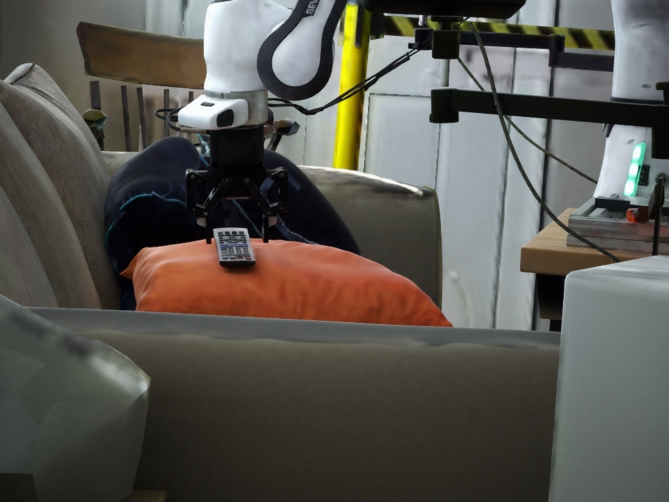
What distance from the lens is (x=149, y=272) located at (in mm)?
3053

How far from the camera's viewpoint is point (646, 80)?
9.814 ft

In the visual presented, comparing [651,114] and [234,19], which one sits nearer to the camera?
[651,114]

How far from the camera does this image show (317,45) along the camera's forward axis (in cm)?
291.4

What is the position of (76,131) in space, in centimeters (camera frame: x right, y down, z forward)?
(-41.6, -19.2, 357.2)

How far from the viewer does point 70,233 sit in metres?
3.03

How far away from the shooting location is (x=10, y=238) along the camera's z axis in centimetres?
227.0

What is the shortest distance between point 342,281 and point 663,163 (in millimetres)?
463

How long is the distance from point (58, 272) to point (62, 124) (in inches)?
26.94

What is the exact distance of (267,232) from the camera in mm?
3095

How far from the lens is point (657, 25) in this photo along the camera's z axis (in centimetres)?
301.2

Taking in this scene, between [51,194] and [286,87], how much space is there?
356 mm

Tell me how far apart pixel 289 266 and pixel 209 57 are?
307 millimetres

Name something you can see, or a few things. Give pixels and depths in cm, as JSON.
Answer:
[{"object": "grey remote controller", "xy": [232, 251], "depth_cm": 304.7}]

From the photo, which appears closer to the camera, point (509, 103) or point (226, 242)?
point (509, 103)

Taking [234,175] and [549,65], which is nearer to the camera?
[234,175]

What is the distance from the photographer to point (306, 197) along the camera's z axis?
348.3cm

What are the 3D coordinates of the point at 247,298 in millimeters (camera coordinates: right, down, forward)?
(-117, 63, 2970)
